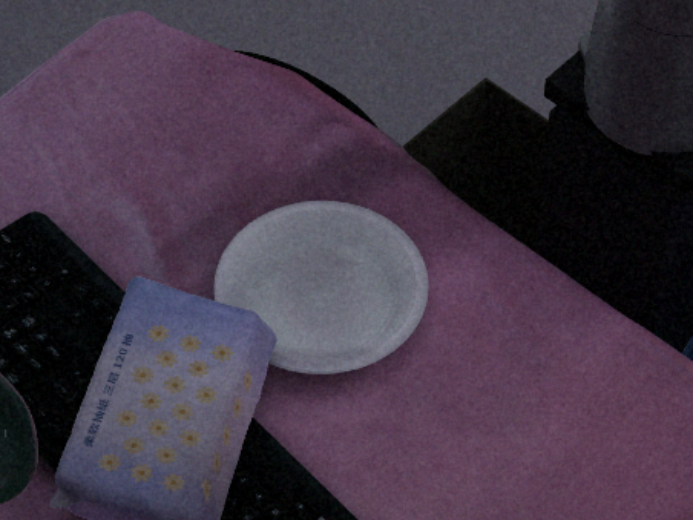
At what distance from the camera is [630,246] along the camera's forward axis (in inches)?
113.08

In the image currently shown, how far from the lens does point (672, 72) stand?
2.714m

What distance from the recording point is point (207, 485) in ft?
8.208

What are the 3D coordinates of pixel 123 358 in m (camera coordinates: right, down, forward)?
(-0.178, 0.078, 2.562)

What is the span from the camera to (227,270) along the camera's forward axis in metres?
2.690

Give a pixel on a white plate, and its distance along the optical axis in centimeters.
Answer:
(281,270), 271.4 centimeters

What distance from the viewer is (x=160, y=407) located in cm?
253.5

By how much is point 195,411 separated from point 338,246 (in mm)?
261

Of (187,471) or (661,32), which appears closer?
(187,471)

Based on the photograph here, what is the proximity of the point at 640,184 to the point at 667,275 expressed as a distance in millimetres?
116

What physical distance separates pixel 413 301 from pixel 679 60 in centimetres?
30.5

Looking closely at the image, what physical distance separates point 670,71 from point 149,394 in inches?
21.05

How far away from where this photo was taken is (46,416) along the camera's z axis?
259.6 centimetres

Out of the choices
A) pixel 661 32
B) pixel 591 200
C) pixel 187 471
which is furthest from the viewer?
pixel 591 200

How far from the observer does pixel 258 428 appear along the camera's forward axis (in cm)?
260.5

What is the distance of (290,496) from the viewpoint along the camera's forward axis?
2.558 metres

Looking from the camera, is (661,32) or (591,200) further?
(591,200)

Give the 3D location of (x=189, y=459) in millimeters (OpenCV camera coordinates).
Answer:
(-122, 155, 2505)
